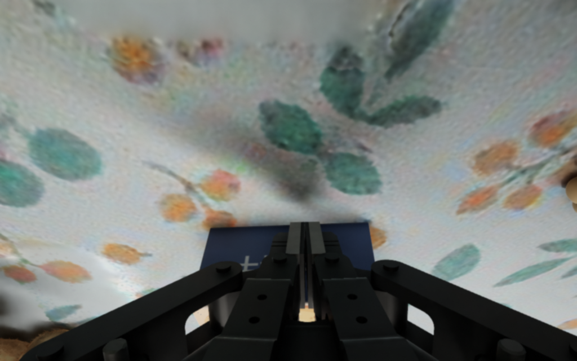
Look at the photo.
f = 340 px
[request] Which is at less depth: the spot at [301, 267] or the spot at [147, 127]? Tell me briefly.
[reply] The spot at [301, 267] is the nearer one.
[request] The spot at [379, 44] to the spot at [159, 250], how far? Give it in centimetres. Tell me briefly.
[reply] Straight line: 16.7 centimetres.
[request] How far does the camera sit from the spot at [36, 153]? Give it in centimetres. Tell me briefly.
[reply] Its depth is about 15.0 centimetres.
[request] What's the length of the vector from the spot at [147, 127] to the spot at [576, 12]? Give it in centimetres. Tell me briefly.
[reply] My estimate is 16.2 centimetres.
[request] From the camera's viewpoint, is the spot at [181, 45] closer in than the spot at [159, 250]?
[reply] yes
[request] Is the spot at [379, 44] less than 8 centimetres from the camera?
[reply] no
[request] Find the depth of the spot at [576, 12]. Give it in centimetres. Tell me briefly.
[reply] The camera is 11.1 centimetres from the spot at [576, 12].
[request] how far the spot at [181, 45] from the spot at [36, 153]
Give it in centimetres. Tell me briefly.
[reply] It comes to 8.9 centimetres.
